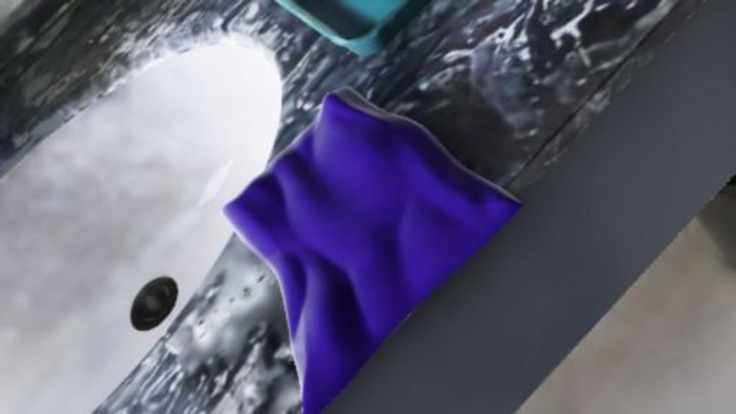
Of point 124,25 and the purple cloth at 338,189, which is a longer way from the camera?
Point 124,25.
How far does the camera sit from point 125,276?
Around 93.1 cm.
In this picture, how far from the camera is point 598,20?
Around 54.5 cm.
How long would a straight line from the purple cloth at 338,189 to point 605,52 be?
Around 18.3 cm.
